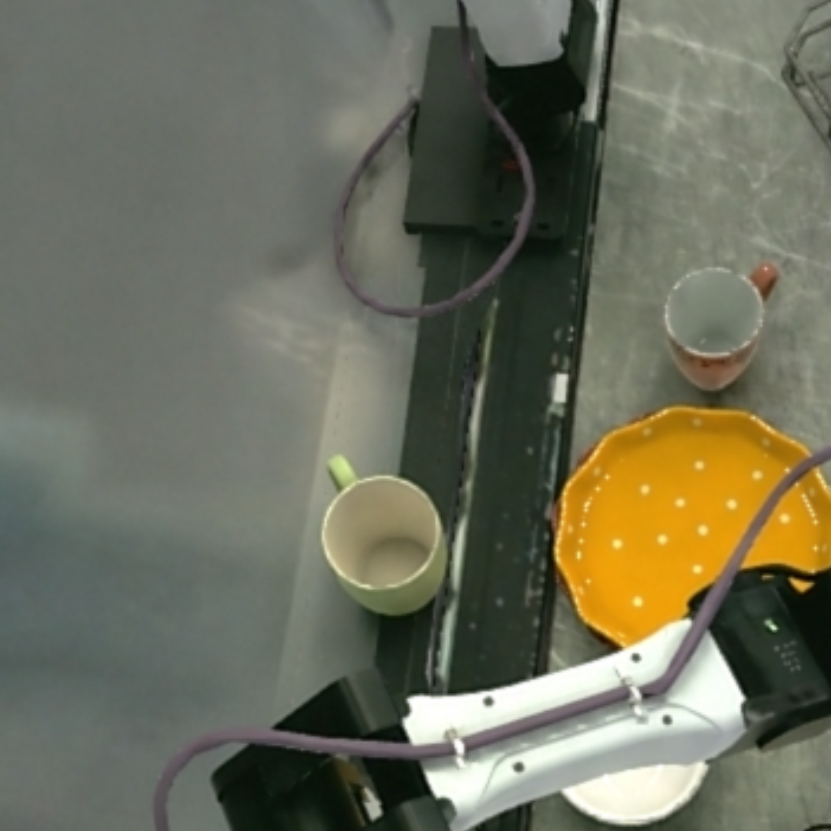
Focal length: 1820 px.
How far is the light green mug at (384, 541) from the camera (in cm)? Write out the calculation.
True span ≈ 9.7 cm
Edge pixels: (379, 612), (389, 476)
Span in pixels = √((389 − 379)² + (612 − 476)²) = 136 px
Depth = focal length × true span / span in pixels = 1820 × 9.7 / 136 = 129.8 cm
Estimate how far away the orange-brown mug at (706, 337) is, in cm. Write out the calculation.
True span ≈ 8.5 cm
Edge pixels: (693, 383), (727, 270)
Span in pixels = √((727 − 693)² + (383 − 270)²) = 118 px
Depth = focal length × true span / span in pixels = 1820 × 8.5 / 118 = 131.1 cm
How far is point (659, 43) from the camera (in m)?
1.47
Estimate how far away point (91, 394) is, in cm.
143.9
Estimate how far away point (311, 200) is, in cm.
146.6
